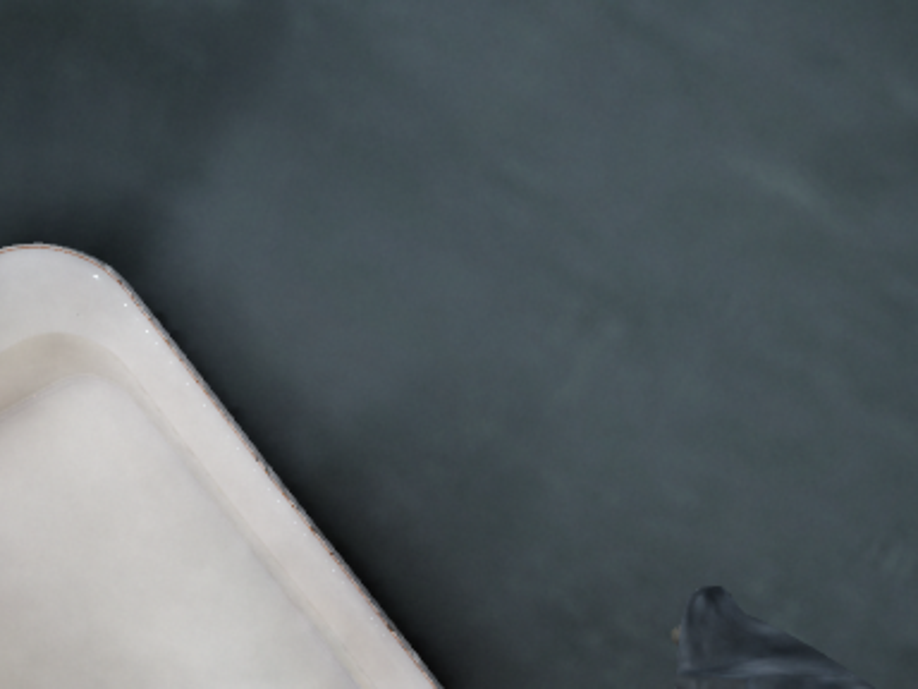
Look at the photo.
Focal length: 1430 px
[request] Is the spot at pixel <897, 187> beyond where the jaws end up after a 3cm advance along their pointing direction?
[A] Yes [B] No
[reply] [A] Yes
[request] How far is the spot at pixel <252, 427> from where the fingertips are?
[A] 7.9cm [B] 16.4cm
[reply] [A] 7.9cm
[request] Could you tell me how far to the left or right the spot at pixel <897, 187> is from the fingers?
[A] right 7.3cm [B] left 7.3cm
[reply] [A] right 7.3cm
